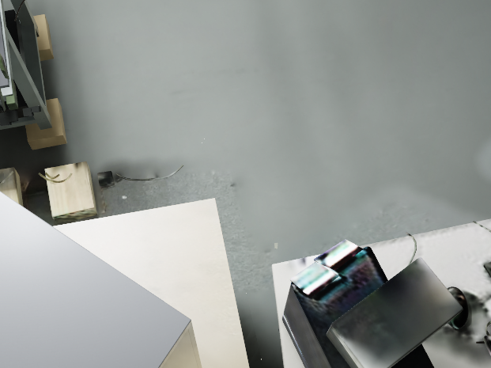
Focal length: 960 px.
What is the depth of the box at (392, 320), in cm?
187.4
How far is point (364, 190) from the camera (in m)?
3.24
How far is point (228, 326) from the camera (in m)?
2.19
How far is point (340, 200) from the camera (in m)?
3.23
